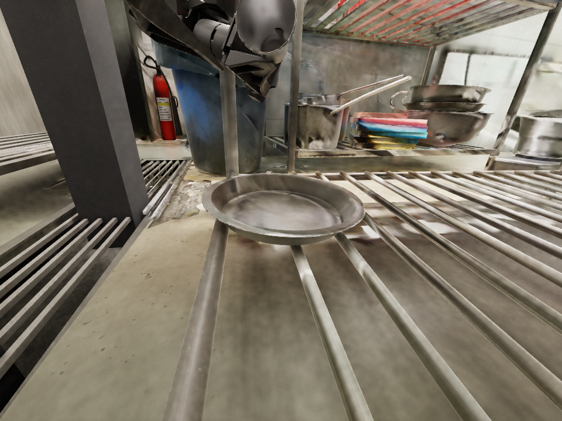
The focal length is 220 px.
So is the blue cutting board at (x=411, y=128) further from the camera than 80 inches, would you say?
No
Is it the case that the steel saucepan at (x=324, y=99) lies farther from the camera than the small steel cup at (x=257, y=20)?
Yes
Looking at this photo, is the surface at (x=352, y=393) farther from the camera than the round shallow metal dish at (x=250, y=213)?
No
